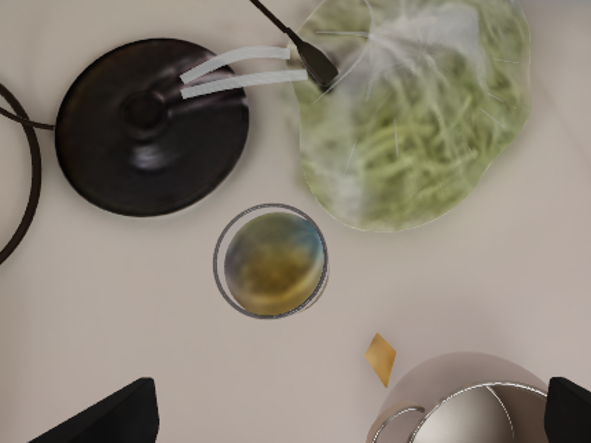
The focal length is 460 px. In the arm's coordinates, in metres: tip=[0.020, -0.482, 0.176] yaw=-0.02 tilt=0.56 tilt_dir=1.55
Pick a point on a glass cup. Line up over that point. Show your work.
Glass cup: at (286, 277)
Spot straight below the gripper: (345, 336)
Error right in the image ≈ -0.038 m
Error up in the image ≈ 0.039 m
Image right, in the arm's axes = (cos(yaw), sin(yaw)) = (cos(-0.02), sin(-0.02)) = (1.000, -0.020)
Image up, in the arm's axes = (-sin(yaw), cos(yaw)) = (0.020, 1.000)
Move = error right · image right + error up · image up = -0.038 · (1.000, -0.020) + 0.039 · (0.020, 1.000) = (-0.037, 0.040) m
Target = tip + move = (0.020, -0.482) + (-0.037, 0.040) = (-0.017, -0.442) m
Length of the move = √((-0.037)² + 0.040²) = 0.054 m
Already lined up (within 0.02 m)? 0.054 ≥ 0.02, so no
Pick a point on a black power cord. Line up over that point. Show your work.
Black power cord: at (322, 77)
Spot straight below the gripper: (345, 336)
Error right in the image ≈ -0.018 m
Error up in the image ≈ 0.185 m
Image right, in the arm's axes = (cos(yaw), sin(yaw)) = (cos(-0.02), sin(-0.02)) = (1.000, -0.020)
Image up, in the arm's axes = (-sin(yaw), cos(yaw)) = (0.020, 1.000)
Move = error right · image right + error up · image up = -0.018 · (1.000, -0.020) + 0.185 · (0.020, 1.000) = (-0.014, 0.185) m
Target = tip + move = (0.020, -0.482) + (-0.014, 0.185) = (0.006, -0.297) m
Length of the move = √((-0.014)² + 0.185²) = 0.186 m
Already lined up (within 0.02 m)? 0.186 ≥ 0.02, so no
